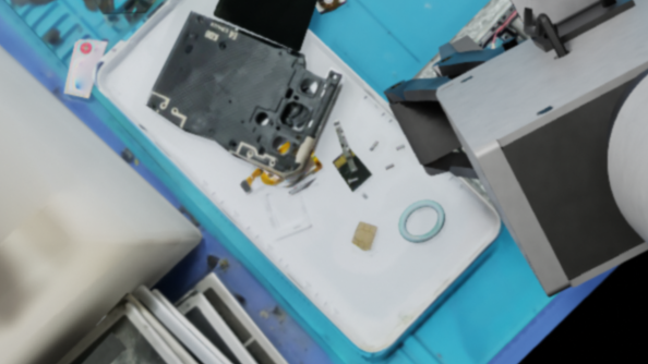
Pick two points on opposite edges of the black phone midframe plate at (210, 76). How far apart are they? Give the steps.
Physical size ≈ 7.1 cm
Opposite edges: (184, 24), (337, 100)
Size in the image = √((337 - 184)² + (100 - 24)²) = 171 px
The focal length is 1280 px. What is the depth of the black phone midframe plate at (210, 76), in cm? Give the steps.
Depth = focal length × physical size / size in the image = 1280 × 7.1 / 171 = 53.1 cm
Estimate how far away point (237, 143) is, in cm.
51.9
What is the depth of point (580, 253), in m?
0.297
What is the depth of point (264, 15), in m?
0.523
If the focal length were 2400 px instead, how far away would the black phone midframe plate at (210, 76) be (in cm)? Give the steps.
Depth = focal length × physical size / size in the image = 2400 × 7.1 / 171 = 99.6 cm
